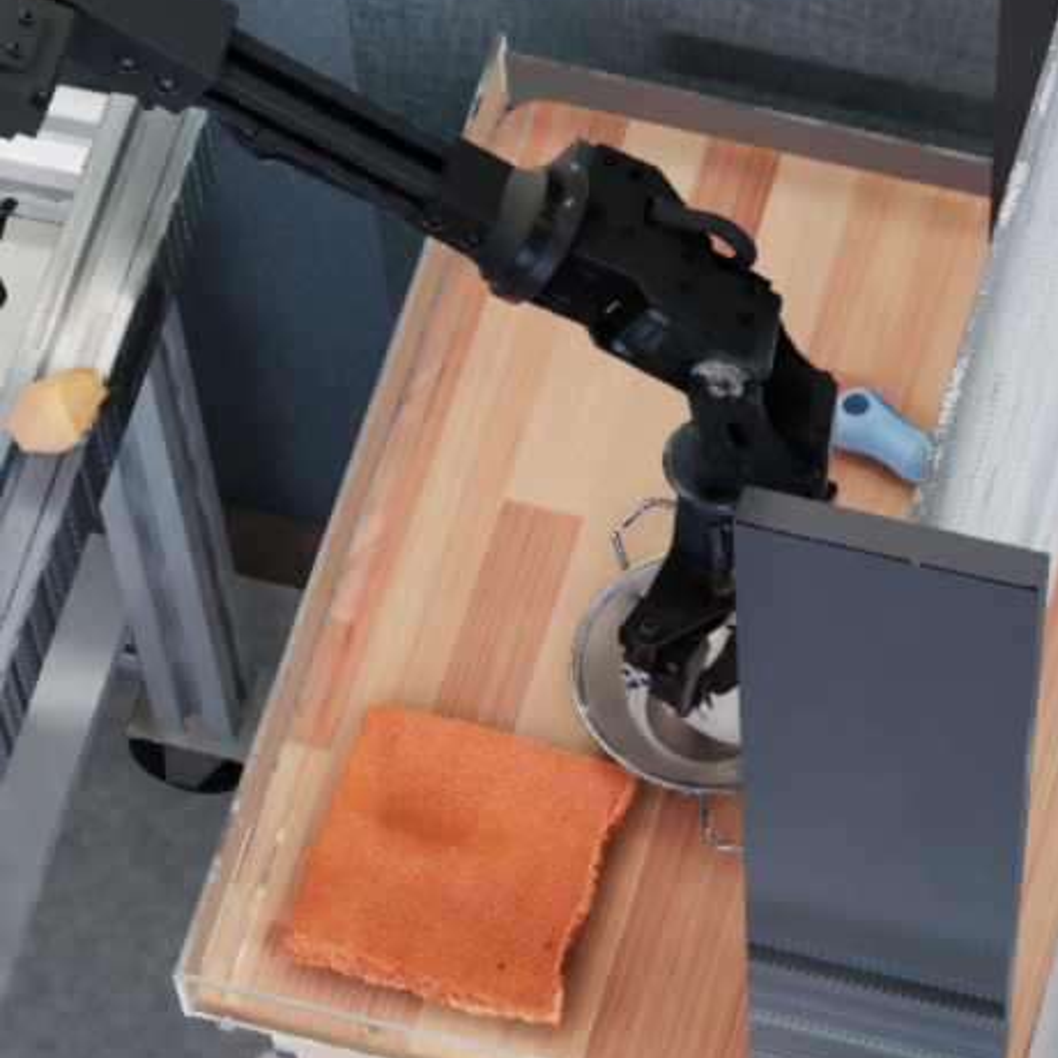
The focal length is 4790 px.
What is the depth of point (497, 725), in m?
1.738
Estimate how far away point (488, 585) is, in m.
1.766
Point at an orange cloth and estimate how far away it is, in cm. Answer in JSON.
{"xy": [426, 882], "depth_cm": 169.5}
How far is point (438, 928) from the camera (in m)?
1.684
